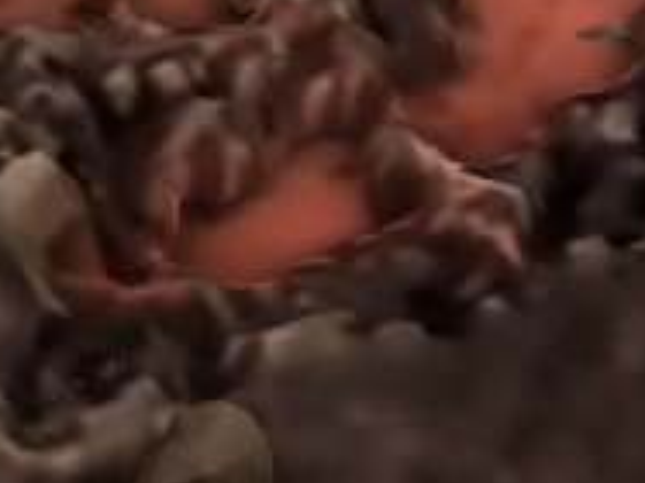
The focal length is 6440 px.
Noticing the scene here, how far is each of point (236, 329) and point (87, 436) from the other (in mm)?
22

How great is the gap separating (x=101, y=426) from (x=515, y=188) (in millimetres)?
53

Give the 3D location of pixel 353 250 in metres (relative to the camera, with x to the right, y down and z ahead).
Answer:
(0.003, 0.001, 0.665)

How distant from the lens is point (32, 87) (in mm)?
665

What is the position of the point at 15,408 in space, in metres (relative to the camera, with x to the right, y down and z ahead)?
(-0.031, 0.017, 0.648)

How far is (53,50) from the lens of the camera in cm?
66.8

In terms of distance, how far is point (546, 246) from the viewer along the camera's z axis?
26.15 inches

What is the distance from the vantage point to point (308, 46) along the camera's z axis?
67.4cm

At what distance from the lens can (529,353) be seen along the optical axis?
65.4cm

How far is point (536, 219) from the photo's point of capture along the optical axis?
2.183 feet

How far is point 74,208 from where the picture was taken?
0.659 m

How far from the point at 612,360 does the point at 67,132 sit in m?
0.061

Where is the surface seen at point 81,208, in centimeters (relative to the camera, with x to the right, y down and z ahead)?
(-2.5, -0.3, 66.0)

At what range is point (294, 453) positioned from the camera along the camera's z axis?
0.647 metres

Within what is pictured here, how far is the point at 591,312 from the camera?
658 mm
